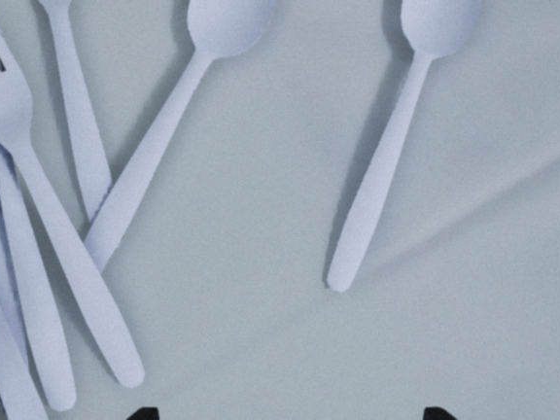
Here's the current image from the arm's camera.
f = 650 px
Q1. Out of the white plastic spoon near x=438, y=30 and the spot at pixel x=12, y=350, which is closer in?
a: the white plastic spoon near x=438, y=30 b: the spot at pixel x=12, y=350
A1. b

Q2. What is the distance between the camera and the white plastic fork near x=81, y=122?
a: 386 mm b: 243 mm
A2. b

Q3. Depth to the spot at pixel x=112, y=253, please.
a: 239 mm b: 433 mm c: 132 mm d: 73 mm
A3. a

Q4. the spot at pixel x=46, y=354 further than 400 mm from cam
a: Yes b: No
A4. b

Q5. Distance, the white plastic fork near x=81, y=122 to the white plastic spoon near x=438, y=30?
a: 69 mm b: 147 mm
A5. b

